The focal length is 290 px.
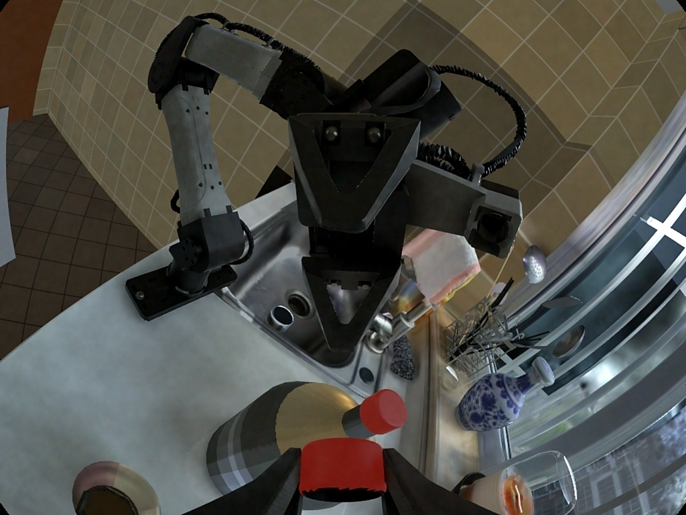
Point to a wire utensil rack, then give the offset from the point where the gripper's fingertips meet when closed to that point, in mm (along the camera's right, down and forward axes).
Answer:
(501, 336), offset (357, 97, 476)

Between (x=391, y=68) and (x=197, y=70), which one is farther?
(x=197, y=70)

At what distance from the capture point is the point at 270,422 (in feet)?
0.676

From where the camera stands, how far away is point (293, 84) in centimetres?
22.3

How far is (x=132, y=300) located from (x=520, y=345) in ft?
2.477

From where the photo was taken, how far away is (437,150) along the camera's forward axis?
6.88 inches

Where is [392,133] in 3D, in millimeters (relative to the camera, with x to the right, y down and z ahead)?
(23, -58, 127)

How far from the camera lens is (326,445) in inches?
3.36

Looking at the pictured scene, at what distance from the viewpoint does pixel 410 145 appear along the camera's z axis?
12.6 centimetres

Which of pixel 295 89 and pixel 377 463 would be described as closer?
pixel 377 463

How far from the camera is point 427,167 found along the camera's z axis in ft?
0.563

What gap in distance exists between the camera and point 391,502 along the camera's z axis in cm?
7.4

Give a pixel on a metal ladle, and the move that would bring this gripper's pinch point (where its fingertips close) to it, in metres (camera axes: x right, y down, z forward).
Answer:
[567,348], offset (0.482, 0.115, 0.379)

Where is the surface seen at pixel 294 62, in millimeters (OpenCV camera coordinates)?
(-45, -179, 224)

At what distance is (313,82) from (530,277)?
0.727 m

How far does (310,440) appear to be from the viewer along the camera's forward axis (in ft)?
0.631

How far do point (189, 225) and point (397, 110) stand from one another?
0.284m

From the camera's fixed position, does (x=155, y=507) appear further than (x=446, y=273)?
No

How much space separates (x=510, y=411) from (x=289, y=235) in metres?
0.771

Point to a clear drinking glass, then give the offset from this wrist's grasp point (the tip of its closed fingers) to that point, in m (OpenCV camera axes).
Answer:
(457,372), offset (0.247, 0.167, 0.463)

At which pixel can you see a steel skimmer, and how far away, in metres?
[530, 268], 0.683 metres
